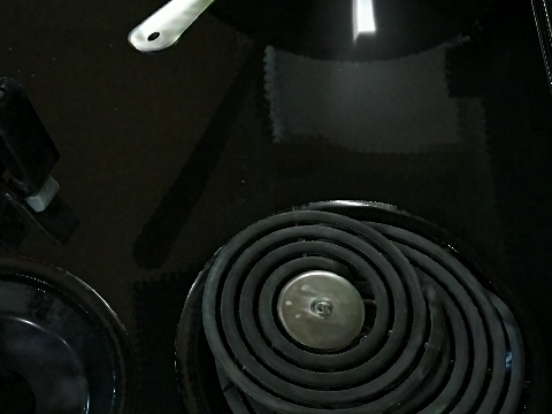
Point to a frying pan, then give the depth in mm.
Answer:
[151, 32], 704 mm

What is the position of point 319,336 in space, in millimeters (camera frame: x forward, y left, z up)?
(695, -26, -78)

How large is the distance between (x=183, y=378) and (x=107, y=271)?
91mm

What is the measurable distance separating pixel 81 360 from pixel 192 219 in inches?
4.64

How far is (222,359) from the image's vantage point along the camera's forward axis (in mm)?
679

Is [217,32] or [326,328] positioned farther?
[217,32]

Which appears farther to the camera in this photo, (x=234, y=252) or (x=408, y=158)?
(x=408, y=158)

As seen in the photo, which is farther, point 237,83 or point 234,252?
point 237,83

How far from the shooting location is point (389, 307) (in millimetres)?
711

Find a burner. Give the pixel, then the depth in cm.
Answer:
[312,298], 70.9 cm

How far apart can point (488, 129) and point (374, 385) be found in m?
0.242

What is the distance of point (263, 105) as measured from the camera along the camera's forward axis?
2.712 ft

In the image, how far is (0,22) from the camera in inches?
33.53

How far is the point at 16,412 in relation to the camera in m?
0.704

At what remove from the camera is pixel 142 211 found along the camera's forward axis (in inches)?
30.13

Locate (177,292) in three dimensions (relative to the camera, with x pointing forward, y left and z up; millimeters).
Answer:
(731, 62, -54)

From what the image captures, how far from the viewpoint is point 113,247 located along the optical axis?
2.450 ft

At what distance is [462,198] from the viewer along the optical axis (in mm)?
793

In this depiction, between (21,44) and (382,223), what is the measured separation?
11.55 inches
